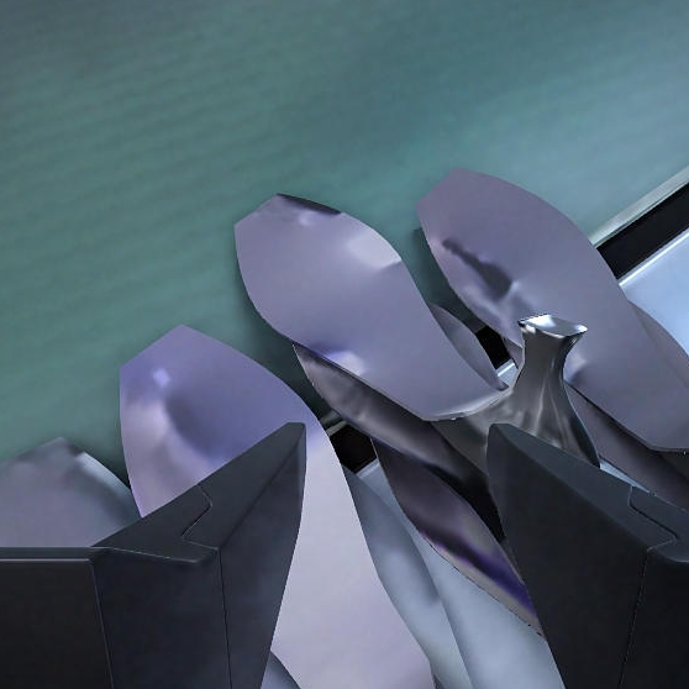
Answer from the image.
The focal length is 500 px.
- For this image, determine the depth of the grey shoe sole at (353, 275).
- ~0.261 m.
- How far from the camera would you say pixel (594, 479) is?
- ~0.077 m.
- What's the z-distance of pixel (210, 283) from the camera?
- ~0.286 m.
